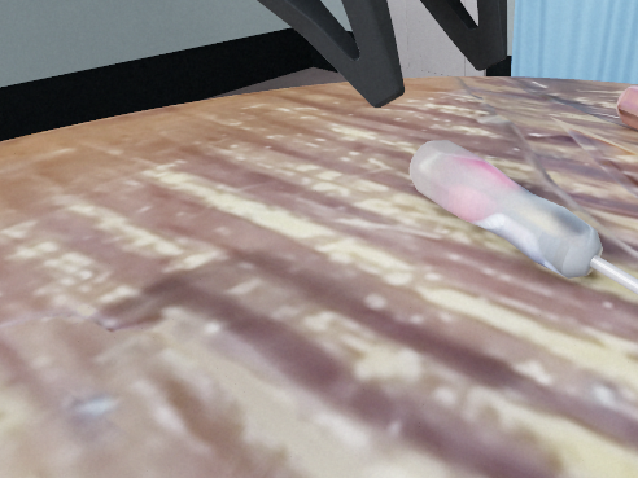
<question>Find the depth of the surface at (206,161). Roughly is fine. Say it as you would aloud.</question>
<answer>twenty-three centimetres</answer>
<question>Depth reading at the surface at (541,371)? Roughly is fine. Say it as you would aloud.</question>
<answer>ten centimetres</answer>
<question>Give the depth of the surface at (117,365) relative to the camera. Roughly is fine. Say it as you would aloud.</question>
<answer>fourteen centimetres</answer>
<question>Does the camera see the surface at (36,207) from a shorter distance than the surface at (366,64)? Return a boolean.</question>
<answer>false</answer>
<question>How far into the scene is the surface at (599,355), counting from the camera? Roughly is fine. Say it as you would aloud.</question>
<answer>ten centimetres</answer>
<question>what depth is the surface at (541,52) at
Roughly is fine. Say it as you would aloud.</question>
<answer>one hundred fifty-nine centimetres</answer>
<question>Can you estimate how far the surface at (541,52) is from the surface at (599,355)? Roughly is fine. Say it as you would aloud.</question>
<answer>one hundred ninety-three centimetres</answer>
